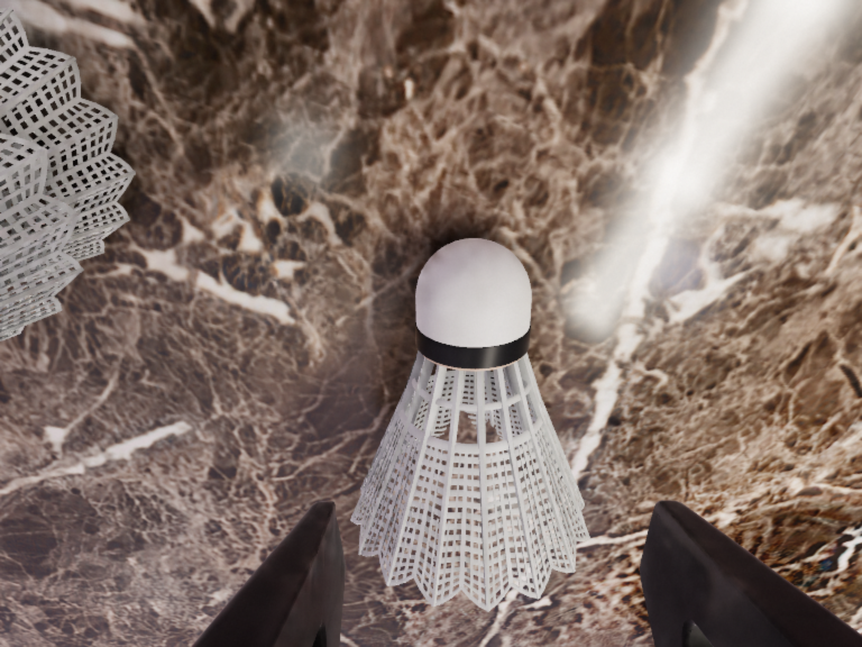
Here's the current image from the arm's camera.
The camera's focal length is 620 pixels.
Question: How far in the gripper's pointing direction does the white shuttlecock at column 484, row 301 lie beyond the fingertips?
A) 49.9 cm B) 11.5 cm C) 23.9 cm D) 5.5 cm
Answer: D

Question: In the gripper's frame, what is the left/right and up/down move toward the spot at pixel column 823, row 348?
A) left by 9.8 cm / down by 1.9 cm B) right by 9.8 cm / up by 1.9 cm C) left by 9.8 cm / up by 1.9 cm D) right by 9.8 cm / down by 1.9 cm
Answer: D

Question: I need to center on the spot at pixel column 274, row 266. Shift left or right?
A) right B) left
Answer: B

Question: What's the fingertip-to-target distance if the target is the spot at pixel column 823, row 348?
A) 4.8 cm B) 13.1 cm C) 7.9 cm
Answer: B

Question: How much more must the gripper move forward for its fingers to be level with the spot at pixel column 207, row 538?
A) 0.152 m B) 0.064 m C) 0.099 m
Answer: C

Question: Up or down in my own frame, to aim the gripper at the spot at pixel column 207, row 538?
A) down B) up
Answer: A

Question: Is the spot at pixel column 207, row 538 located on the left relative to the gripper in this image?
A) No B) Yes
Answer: B

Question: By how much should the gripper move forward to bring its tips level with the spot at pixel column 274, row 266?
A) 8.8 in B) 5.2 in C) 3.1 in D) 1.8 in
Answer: C

